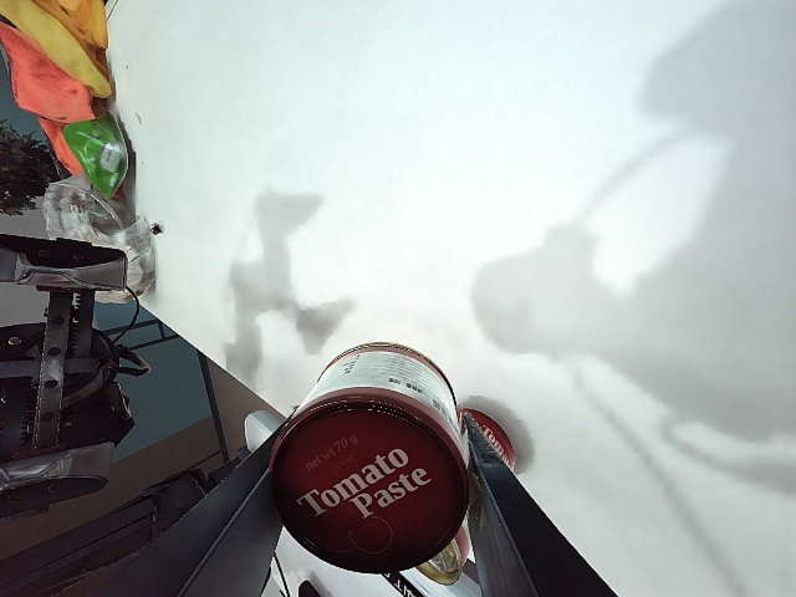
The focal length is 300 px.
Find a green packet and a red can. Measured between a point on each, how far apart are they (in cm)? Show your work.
Green packet: at (108, 173), depth ≈ 54.5 cm
Red can: at (387, 439), depth ≈ 7.3 cm
Offset in the image plane ≈ 58.6 cm
Depth offset = 54.5 - 7.3 = 47.2 cm
Straight-line distance = √(offset in the image plane² + depth offset²) = √(58.6² + 47.2²) = 75.2 cm
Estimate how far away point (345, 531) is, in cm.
7.9
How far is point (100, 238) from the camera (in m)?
0.58
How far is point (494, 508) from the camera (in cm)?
6.7
